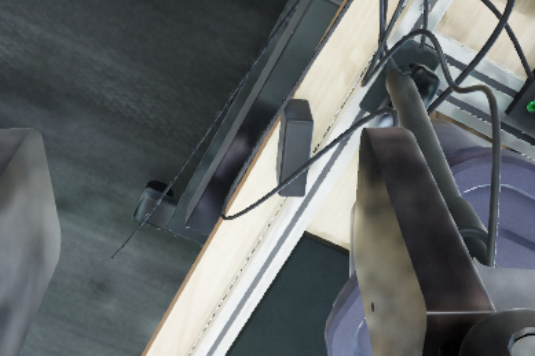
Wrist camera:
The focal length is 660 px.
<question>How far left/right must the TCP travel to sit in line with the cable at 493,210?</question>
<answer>15.0cm to the right</answer>
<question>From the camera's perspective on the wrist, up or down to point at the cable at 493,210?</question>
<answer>Down</answer>
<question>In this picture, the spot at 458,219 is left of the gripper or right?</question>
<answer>Right</answer>
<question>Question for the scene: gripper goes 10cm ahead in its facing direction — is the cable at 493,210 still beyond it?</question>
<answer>Yes</answer>
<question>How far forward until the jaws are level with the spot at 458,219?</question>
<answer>About 29.4cm</answer>
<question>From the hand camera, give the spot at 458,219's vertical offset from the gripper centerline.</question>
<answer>21.3cm down</answer>
